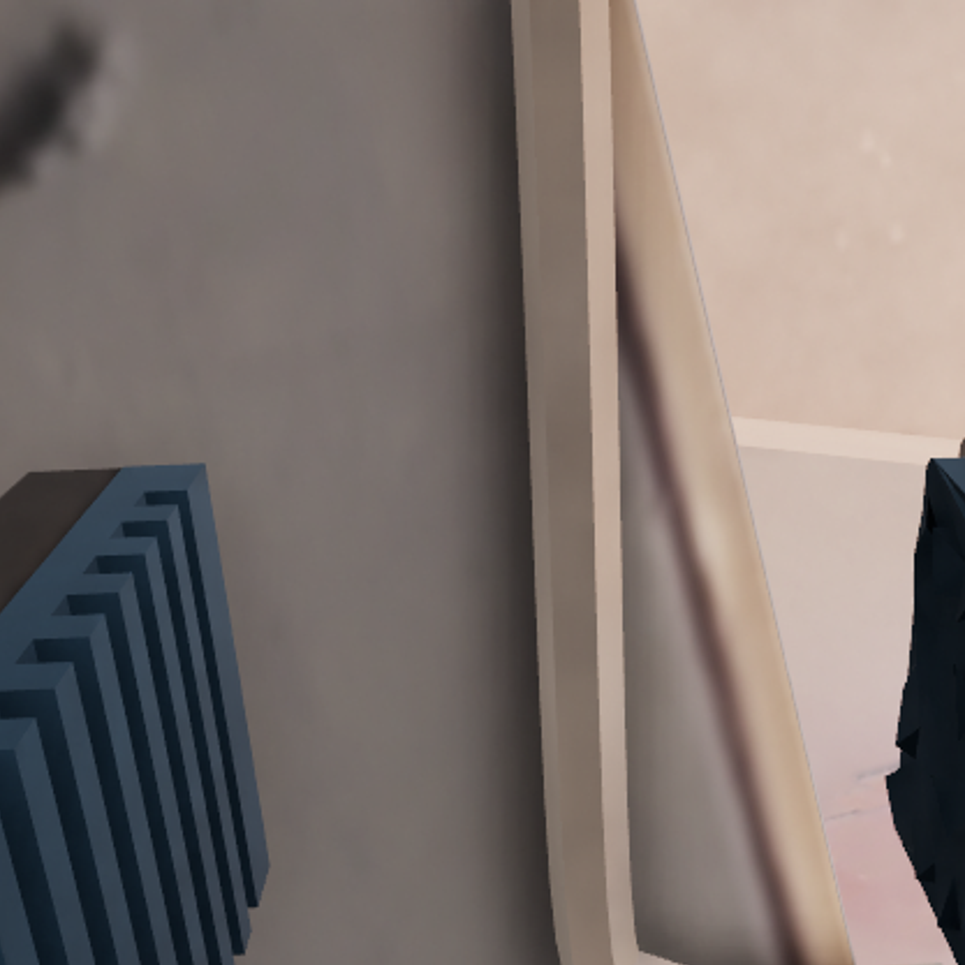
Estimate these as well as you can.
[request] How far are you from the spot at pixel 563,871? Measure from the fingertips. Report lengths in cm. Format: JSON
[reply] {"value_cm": 5}
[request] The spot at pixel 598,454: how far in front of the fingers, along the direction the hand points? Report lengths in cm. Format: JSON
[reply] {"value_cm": 4}
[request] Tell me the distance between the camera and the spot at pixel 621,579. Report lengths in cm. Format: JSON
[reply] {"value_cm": 11}
